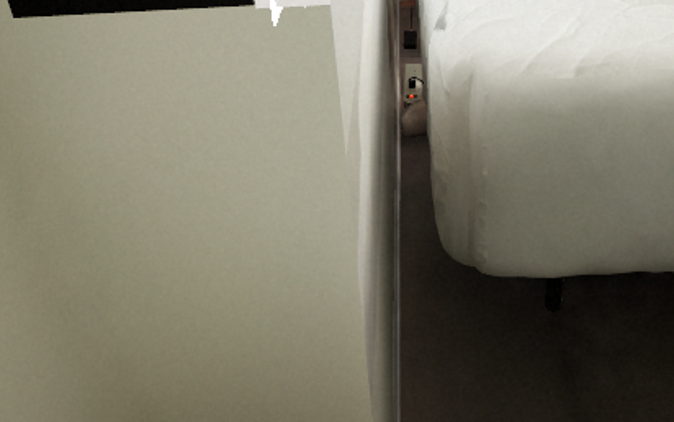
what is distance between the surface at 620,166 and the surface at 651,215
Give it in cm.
Around 9.8 centimeters, point to point.
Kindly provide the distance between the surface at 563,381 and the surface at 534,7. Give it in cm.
Around 67.6 centimeters, point to point.
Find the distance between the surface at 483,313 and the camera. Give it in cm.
149.8 centimeters or so.
